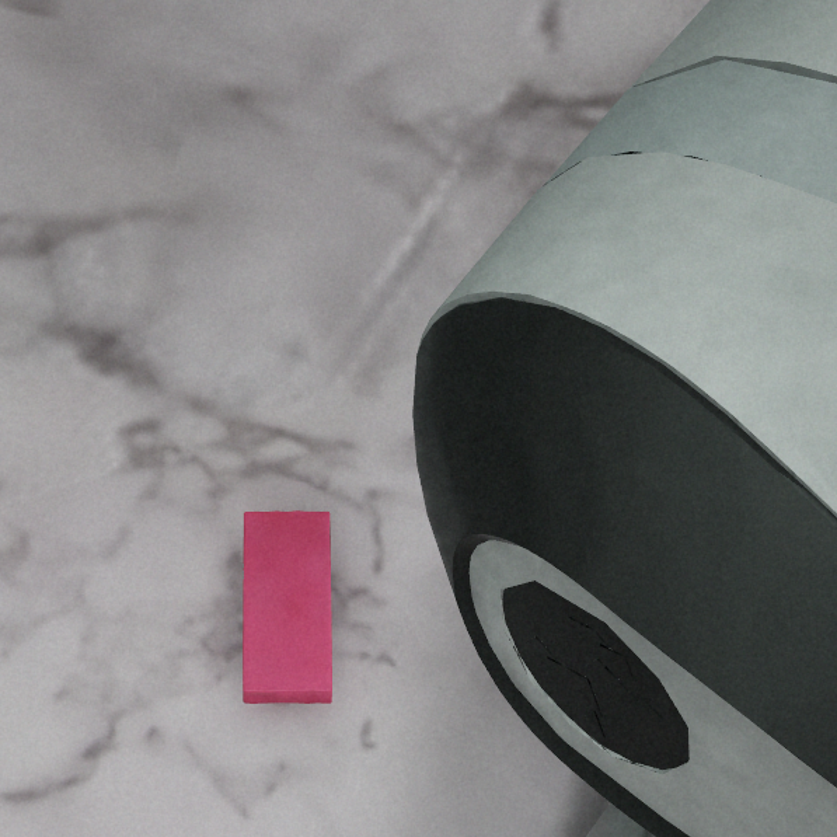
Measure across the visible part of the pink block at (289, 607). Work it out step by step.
Physical size ≈ 1.9 cm
Edges: (242, 607), (330, 607)
Size in the image = 330 - 242 = 88 px
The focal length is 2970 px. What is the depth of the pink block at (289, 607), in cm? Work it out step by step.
Distance from the camera = focal length · physical size / size in the image = 2970 · 1.9 / 88 = 64.1 cm
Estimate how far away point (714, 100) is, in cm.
38.6
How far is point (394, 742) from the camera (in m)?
0.624
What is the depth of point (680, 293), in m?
0.364
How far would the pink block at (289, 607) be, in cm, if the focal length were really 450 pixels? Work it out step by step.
Distance from the camera = focal length · physical size / size in the image = 450 · 1.9 / 88 = 9.7 cm
